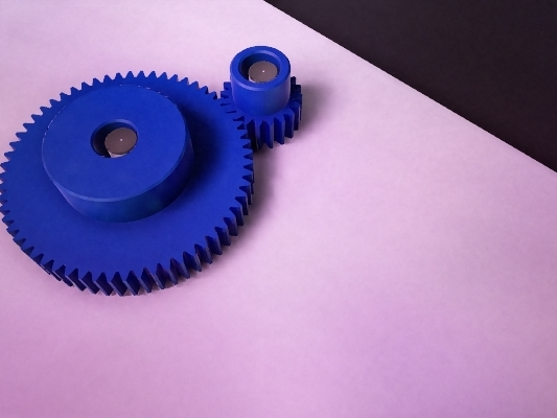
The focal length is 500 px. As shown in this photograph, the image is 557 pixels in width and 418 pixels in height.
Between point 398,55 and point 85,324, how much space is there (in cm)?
12.6

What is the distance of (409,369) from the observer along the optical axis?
0.110m

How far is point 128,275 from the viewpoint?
11.1 cm

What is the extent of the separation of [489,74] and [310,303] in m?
0.101

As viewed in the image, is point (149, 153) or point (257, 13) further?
point (257, 13)

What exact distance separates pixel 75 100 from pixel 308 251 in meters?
0.067

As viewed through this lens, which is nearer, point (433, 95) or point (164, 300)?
point (164, 300)

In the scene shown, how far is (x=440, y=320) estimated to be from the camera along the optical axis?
0.378 feet

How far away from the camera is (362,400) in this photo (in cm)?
10.7

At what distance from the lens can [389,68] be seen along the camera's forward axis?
6.44 inches

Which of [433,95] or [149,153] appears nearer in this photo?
[149,153]

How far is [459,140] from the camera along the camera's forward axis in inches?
5.53

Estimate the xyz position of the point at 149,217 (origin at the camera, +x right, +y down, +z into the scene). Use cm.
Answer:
(-3.0, 0.2, 11.8)

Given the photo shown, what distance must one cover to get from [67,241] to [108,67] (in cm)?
6.5

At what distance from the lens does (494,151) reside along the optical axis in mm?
139

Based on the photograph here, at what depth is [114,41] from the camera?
0.160 metres

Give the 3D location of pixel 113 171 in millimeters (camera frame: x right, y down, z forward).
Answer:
(-37, -8, 111)
